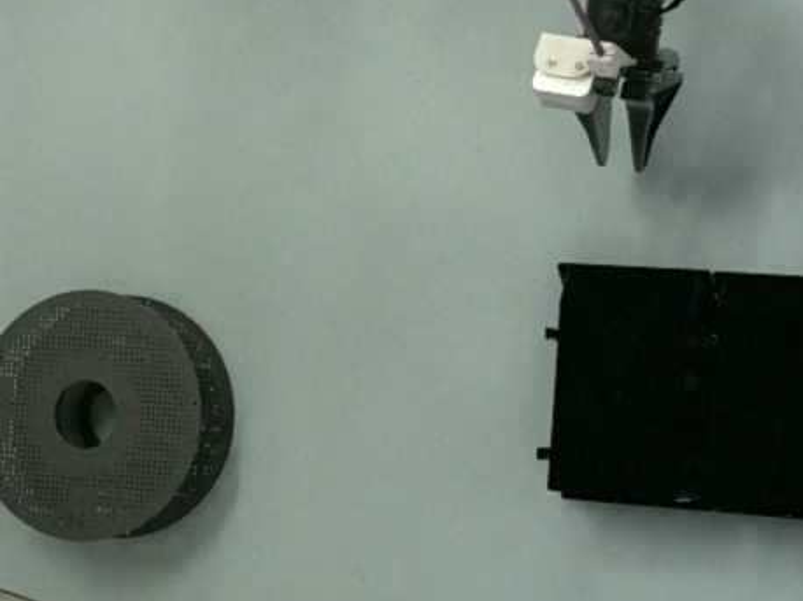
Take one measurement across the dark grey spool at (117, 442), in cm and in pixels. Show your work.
Real size: about 19.4 cm
Edge pixels: (117, 293), (117, 537)
Size in the image = 537 - 293 = 244 px
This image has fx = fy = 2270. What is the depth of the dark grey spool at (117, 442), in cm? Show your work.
Depth = focal length * real size / size in the image = 2270 * 19.4 / 244 = 180.5 cm
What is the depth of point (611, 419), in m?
1.685
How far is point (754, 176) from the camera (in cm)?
175.2
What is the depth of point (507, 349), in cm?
179.4
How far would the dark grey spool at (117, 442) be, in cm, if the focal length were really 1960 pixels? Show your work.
Depth = focal length * real size / size in the image = 1960 * 19.4 / 244 = 155.8 cm
